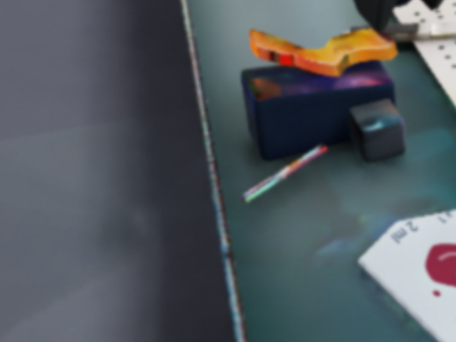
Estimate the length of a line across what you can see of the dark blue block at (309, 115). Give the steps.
Real size ~ 6.0 cm
Endpoints: (246, 116), (399, 114)
Apparent size = sqrt((399 - 246)**2 + (116 - 114)**2) = 153 px
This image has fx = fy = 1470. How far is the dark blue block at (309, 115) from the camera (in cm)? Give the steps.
Distance = focal length * real size / apparent size = 1470 * 6.0 / 153 = 57.6 cm
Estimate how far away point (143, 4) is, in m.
2.217
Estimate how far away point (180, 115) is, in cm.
194.6
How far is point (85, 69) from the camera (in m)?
2.078
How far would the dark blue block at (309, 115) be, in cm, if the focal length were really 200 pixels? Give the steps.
Distance = focal length * real size / apparent size = 200 * 6.0 / 153 = 7.8 cm
